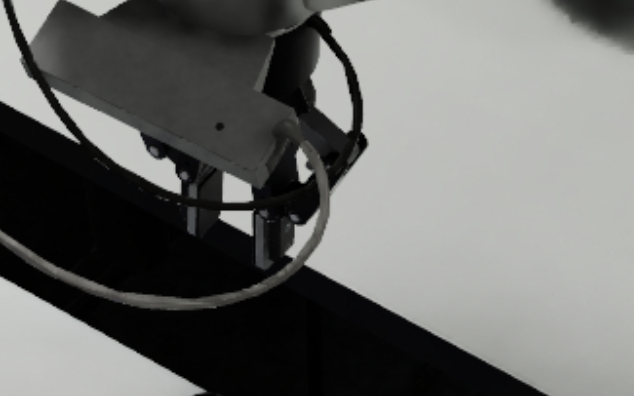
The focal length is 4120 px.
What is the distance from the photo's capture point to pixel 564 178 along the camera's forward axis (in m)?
2.170

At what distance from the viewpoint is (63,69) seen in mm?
1871

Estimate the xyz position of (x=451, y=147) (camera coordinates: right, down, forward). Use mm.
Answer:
(72, -27, 2195)

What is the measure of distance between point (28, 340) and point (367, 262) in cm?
18.4

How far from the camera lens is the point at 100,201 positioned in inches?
117.35

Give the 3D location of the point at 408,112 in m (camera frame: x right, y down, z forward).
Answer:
(0.049, -0.046, 2.219)

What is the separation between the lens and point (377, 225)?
7.072 ft

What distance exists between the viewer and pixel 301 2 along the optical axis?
73.82 inches

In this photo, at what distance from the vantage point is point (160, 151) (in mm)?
2005

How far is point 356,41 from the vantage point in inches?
89.17

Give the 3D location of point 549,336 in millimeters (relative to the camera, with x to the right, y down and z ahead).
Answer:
(117, 70, 2085)

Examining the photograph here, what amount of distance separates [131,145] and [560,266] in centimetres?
25.3

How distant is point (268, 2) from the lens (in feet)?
6.116

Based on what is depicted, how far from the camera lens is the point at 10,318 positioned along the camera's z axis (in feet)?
6.886
